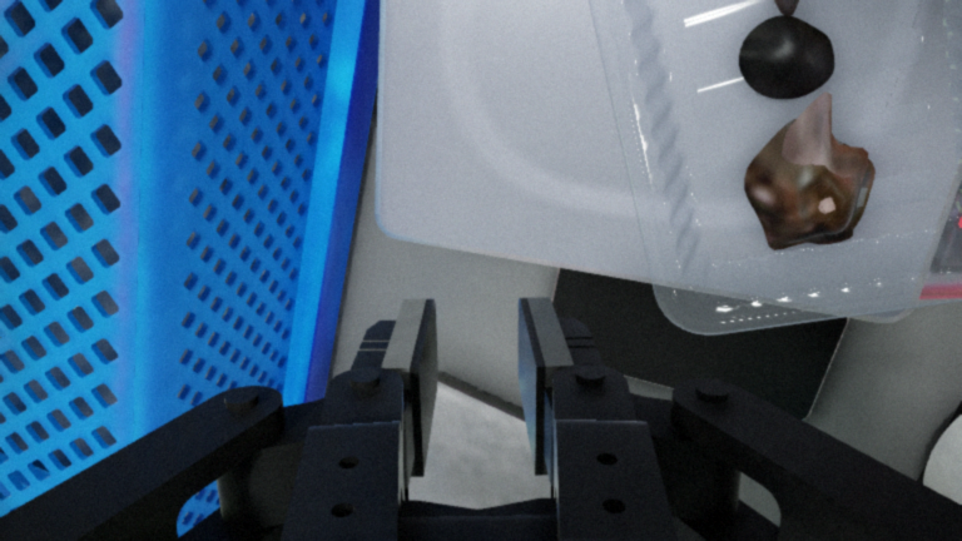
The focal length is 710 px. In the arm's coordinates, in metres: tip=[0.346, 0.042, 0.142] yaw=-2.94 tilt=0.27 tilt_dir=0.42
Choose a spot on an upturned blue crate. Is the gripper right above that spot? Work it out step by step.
Upturned blue crate: at (153, 296)
Where the gripper would land: (572, 177)
Error right in the picture: about -0.171 m
Error up in the picture: about -0.049 m
Picture right, in the arm's axes = (cos(yaw), sin(yaw)) = (cos(-2.94), sin(-2.94)) = (-0.980, -0.200)
Picture up, in the arm's axes = (-sin(yaw), cos(yaw)) = (0.200, -0.980)
Move = error right * picture right + error up * picture up = -0.171 * (-0.980, -0.200) + (-0.049) * (0.200, -0.980) = (0.158, 0.082) m
New position = tip + move = (0.346, 0.042) + (0.158, 0.082) = (0.504, 0.124) m
Distance to move = sqrt(0.158^2 + 0.082^2) = 0.178 m
Lined up (within 0.02 m)? 0.178 >= 0.02, so no
